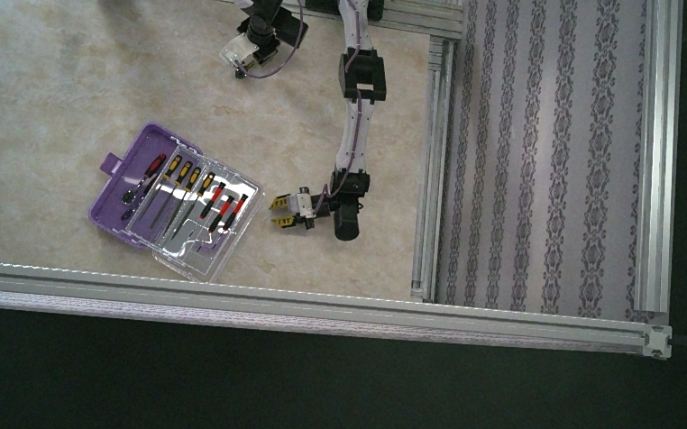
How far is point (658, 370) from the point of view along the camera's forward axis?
2.801m

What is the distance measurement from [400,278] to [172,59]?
77.5 centimetres

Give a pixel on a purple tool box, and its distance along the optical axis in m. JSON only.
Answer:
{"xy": [201, 269], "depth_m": 1.649}

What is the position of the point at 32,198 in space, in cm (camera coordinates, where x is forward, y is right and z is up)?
(170.3, -71.7, 3.6)

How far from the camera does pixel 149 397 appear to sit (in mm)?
2449

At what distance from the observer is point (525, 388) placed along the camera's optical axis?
269.5cm

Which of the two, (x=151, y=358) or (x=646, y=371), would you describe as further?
(x=646, y=371)

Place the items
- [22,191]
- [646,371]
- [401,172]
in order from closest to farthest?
[22,191] < [401,172] < [646,371]

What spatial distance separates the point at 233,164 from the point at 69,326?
1.015 m

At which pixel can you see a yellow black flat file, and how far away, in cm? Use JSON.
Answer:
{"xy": [186, 171], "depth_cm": 168.5}

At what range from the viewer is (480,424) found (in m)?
2.650

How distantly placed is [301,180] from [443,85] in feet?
1.562

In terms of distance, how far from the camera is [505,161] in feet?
5.099

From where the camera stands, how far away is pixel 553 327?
3.049ft

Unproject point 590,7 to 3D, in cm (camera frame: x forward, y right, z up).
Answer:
(125.2, 41.9, 35.0)

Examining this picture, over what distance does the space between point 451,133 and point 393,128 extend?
16.7 cm

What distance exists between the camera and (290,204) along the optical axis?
1668 millimetres

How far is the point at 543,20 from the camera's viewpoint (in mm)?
1443

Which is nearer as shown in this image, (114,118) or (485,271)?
(485,271)
